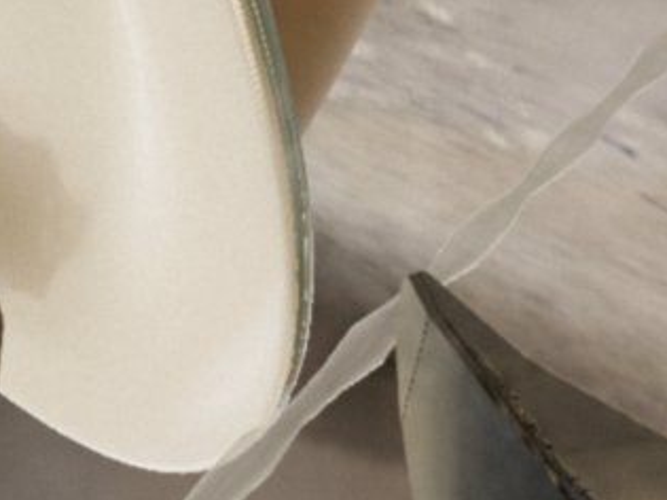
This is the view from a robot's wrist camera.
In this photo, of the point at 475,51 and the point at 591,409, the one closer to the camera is the point at 591,409.
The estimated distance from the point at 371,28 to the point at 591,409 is 0.166 m.
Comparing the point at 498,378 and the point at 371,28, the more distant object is the point at 371,28.
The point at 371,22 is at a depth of 0.255 m.
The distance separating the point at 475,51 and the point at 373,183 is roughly 0.058 m.
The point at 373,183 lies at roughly 0.289 m from the camera.
